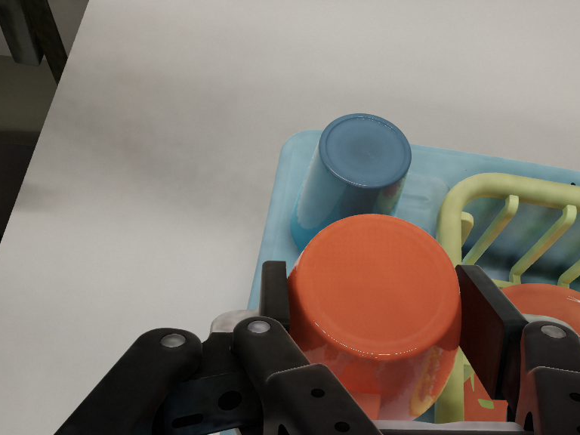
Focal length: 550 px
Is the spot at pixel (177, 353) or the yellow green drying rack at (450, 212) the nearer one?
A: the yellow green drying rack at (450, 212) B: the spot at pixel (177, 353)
B
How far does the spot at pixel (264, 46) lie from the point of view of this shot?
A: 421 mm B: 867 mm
A
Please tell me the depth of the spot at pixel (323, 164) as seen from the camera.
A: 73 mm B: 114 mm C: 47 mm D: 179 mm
D
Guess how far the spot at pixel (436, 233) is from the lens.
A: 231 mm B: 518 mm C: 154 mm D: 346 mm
A
